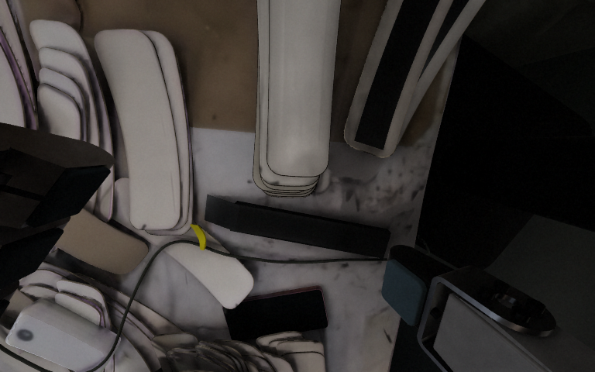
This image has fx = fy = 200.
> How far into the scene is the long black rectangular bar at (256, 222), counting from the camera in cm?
28.6
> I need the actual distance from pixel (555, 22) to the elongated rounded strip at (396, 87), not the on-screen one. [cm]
63.2
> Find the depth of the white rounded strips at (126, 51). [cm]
24.1
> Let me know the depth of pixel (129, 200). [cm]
28.8
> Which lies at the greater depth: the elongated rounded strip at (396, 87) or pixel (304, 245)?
pixel (304, 245)
